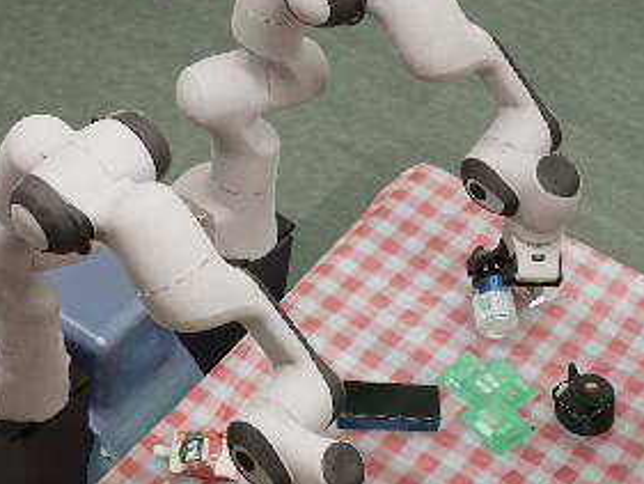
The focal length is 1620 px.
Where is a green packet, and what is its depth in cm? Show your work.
Location: (507, 381)
Edges: (481, 370), (524, 405)
Apparent size = √((524 - 481)² + (405 - 370)²) = 55 px
Actual size ≈ 9.1 cm
Distance from the camera = focal length × actual size / apparent size = 1620 × 9.1 / 55 = 268.0 cm
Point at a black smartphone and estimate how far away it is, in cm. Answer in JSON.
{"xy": [372, 407], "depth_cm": 252.7}
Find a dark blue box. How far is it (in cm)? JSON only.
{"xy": [347, 420], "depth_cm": 253.4}
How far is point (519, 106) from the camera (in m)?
2.430
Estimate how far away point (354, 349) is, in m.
2.667
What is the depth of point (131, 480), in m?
2.446
